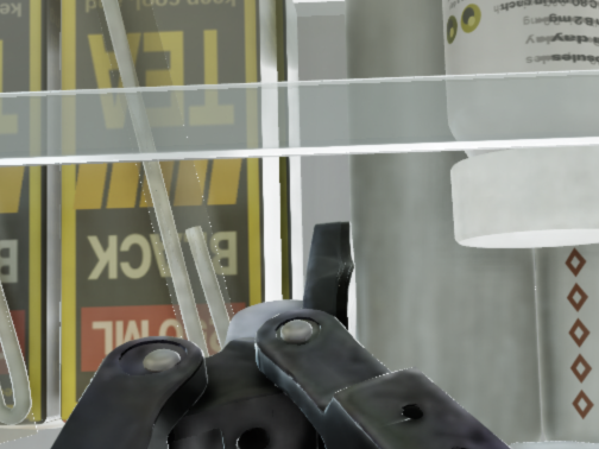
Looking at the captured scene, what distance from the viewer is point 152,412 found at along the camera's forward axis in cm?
10.4

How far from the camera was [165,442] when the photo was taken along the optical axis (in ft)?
0.352

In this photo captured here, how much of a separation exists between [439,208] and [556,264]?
40 mm

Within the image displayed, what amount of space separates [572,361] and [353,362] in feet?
0.478

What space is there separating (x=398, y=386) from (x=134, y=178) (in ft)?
0.453

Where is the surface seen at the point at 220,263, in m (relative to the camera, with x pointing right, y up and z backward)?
(-0.020, -0.010, -0.217)

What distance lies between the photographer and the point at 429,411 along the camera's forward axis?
94mm

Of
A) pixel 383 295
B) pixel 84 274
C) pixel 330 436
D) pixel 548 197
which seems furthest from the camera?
pixel 383 295

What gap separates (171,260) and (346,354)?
0.355 ft

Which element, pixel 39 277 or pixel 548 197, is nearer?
pixel 548 197

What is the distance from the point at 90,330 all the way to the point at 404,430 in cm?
14.3

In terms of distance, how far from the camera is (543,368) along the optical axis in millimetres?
251

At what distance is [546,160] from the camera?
0.185 meters

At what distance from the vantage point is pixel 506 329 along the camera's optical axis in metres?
0.236

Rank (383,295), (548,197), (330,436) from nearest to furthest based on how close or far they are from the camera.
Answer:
(330,436) < (548,197) < (383,295)

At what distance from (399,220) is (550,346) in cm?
5.9

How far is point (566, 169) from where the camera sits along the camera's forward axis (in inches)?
7.24

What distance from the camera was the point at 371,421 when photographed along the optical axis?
9.3 centimetres

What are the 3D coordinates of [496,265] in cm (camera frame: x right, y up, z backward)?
(5.5, -1.2, -23.7)

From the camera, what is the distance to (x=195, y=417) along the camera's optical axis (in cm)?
11.4

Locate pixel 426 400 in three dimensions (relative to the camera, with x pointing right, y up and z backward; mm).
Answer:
(14, -20, -96)

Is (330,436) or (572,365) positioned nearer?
(330,436)

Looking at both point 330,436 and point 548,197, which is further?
point 548,197
